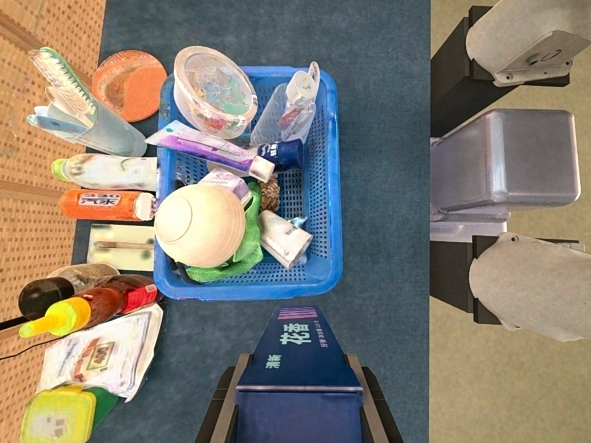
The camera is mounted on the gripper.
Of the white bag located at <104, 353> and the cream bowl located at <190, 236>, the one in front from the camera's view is the cream bowl.
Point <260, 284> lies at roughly 266 millimetres from the camera.
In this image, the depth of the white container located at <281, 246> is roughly 284 millimetres.
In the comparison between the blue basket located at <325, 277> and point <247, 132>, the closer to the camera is the blue basket located at <325, 277>.
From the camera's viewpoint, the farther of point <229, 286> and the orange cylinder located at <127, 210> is the orange cylinder located at <127, 210>.
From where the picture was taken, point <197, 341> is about 353 millimetres away.
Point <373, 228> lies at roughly 369 millimetres from the camera.
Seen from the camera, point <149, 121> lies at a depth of 384 millimetres.
